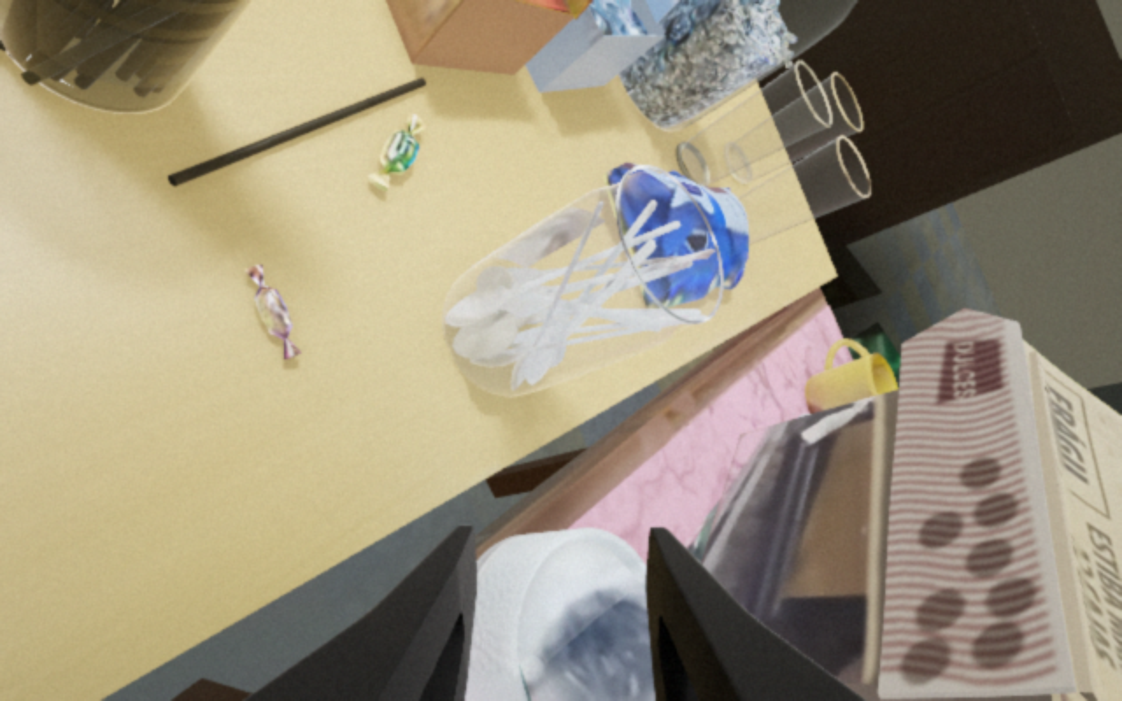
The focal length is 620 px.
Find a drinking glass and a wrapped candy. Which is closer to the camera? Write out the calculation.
Drinking glass: pixel (766, 209), depth ≈ 66.1 cm
Wrapped candy: pixel (277, 307), depth ≈ 31.7 cm
Comparison: 31.7 < 66.1
Closer to the camera: wrapped candy
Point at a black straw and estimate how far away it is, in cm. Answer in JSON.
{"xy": [249, 148], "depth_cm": 33.6}
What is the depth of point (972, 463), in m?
0.339
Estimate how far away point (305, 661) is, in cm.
6.5
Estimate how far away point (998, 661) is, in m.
0.262
